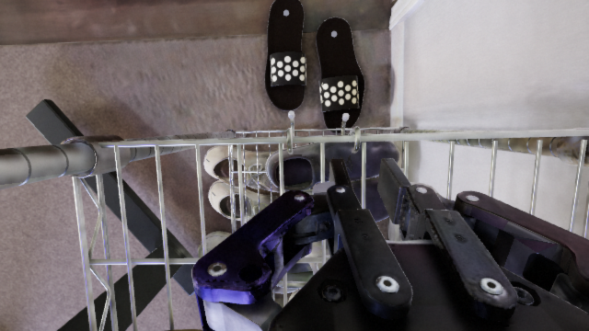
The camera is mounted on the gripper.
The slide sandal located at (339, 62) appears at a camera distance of 73.2 cm.
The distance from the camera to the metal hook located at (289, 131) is 19.8 cm.
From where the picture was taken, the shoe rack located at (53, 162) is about 16.9 cm away.
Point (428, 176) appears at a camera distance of 57.6 cm.
